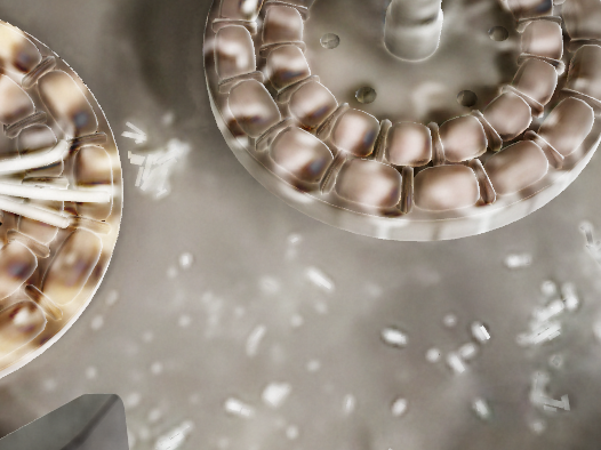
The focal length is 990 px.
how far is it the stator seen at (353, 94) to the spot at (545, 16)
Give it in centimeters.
about 7.1 centimeters
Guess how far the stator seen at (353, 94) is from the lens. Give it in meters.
about 0.318 meters
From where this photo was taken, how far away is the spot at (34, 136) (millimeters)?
about 335 millimeters
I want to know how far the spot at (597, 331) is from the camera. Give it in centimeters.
about 33.9 centimeters
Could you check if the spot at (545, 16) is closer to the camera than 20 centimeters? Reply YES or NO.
NO
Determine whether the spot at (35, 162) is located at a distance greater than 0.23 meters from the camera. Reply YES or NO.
YES
